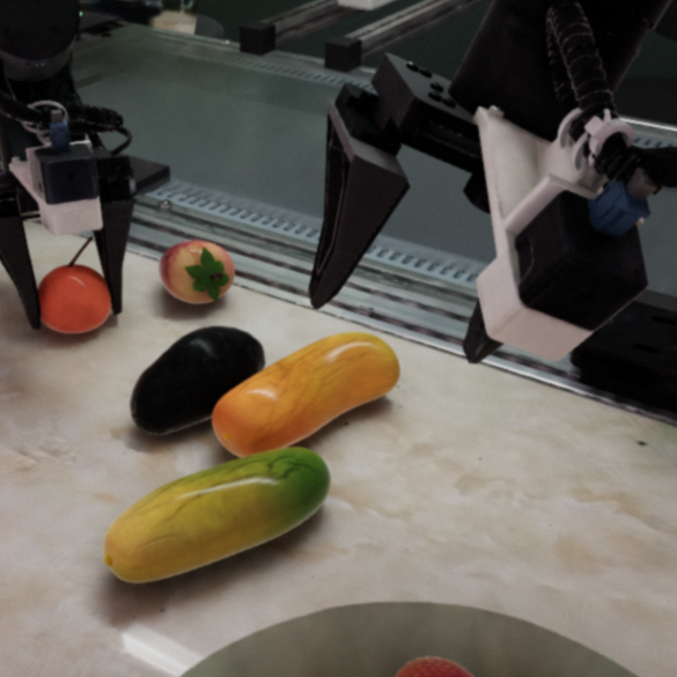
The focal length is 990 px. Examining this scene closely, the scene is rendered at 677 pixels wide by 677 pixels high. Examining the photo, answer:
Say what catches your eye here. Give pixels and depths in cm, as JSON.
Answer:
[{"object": "dark avocado", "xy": [233, 353], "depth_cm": 58.7}, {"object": "green yellow elongated fruit", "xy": [207, 500], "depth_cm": 47.5}, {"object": "red yellow strawberry", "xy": [184, 263], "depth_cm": 68.5}, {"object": "orange yellow elongated fruit", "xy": [336, 389], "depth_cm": 57.9}]

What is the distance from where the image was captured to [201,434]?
0.584 m

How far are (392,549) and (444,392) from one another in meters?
0.146

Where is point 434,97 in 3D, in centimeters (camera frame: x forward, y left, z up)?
(36.0, -3.5, 8.7)

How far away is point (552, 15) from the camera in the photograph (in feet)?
1.058

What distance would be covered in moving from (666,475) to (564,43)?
12.69 inches

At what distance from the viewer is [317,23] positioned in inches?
52.40

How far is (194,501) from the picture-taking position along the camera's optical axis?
47.3 centimetres

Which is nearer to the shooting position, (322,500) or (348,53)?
(322,500)

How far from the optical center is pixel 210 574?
0.488 meters

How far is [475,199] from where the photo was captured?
37.4cm

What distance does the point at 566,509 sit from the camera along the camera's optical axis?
0.535 meters

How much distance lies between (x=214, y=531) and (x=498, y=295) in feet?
0.697

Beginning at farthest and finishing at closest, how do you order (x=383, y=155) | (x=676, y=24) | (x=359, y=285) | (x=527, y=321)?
(x=676, y=24) → (x=359, y=285) → (x=383, y=155) → (x=527, y=321)

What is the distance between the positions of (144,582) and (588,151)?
29.8cm

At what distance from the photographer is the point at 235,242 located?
0.800 m

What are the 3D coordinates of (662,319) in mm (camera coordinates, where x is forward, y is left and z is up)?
(655, -213, 12)

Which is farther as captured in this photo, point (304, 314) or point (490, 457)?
point (304, 314)
